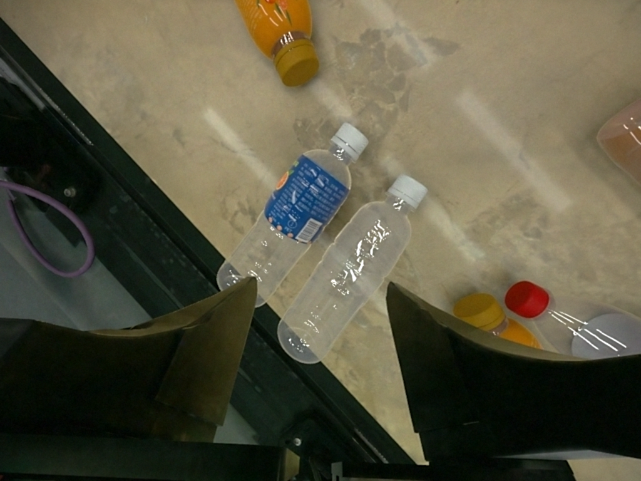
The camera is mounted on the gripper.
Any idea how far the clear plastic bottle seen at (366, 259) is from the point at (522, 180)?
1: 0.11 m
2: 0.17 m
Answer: 2: 0.17 m
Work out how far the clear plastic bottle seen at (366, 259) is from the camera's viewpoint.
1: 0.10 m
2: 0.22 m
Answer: 2: 0.22 m
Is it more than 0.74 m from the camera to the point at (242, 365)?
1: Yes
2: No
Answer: 2: No
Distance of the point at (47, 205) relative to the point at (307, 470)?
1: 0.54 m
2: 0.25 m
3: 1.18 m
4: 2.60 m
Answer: 1: 0.54 m
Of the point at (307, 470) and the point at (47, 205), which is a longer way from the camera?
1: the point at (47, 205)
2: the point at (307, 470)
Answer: 1: the point at (47, 205)
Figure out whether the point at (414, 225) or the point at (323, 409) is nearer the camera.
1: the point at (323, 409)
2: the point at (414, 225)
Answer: 2: the point at (414, 225)
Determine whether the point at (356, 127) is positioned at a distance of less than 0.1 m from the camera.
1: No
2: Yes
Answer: 1: No
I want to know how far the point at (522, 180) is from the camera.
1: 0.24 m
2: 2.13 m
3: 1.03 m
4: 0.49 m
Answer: 1: 0.24 m
